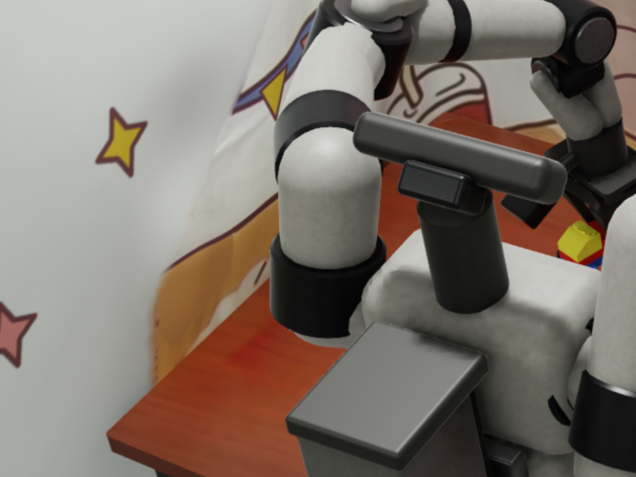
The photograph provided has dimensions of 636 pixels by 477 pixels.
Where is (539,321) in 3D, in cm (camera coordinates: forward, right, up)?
(226.6, 17.2, -6.5)

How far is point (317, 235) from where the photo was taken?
2.343 metres

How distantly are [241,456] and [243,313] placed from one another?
224 millimetres

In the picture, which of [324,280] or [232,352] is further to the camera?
[232,352]

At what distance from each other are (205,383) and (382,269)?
707 mm

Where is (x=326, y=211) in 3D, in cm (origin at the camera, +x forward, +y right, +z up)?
(232.4, 0.7, 2.1)

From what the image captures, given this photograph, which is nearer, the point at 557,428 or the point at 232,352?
the point at 557,428

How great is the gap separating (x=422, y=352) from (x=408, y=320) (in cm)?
6.5

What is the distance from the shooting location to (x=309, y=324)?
2.384m

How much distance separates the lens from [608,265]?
2220 millimetres

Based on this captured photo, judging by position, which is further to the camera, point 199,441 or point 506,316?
point 199,441

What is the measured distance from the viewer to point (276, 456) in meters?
2.922

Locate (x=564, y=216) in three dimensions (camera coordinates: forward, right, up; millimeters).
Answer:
(3134, 265, 24)

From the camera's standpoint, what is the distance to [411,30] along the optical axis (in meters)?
2.577

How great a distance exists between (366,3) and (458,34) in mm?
135

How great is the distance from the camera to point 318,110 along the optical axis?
7.752ft

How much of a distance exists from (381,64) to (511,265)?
29.1 centimetres

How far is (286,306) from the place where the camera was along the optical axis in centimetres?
238.8

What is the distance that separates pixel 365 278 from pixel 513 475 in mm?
202

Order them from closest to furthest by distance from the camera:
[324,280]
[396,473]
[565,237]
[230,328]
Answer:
1. [396,473]
2. [324,280]
3. [565,237]
4. [230,328]

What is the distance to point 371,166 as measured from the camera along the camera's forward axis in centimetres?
233.1

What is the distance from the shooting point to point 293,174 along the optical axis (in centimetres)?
232.5

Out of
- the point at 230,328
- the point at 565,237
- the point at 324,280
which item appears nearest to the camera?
the point at 324,280
